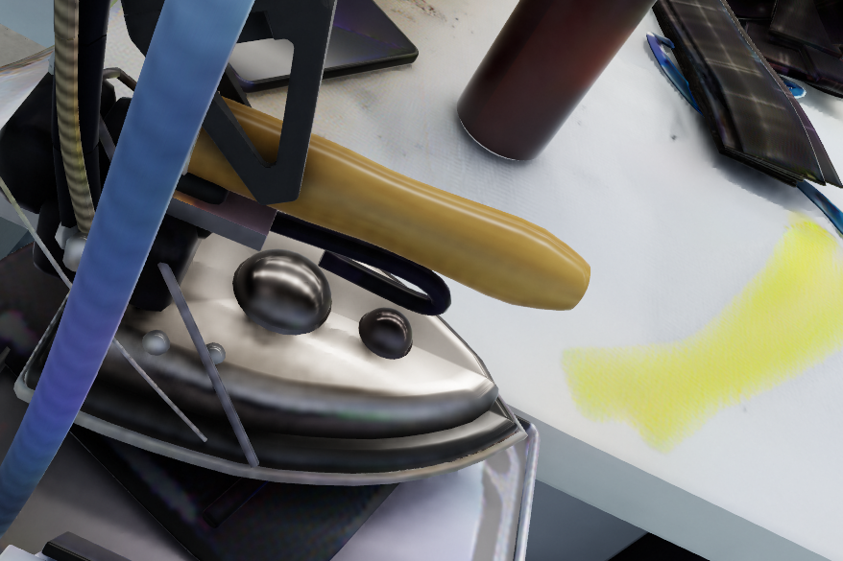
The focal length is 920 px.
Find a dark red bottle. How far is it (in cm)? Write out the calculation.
Location: (559, 31)
Edges: (515, 6), (602, 72)
Size in pixels = sqrt((602 - 515)**2 + (72 - 6)**2) = 109 px
Physical size ~ 6.8 cm
Depth = focal length * physical size / size in pixels = 920 * 6.8 / 109 = 57.4 cm
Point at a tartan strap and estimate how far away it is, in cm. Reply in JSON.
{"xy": [779, 142], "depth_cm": 74.5}
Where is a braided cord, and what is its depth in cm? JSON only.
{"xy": [80, 191], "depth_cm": 30.3}
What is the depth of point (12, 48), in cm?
122.5
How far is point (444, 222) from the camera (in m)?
0.340
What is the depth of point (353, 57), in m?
0.608
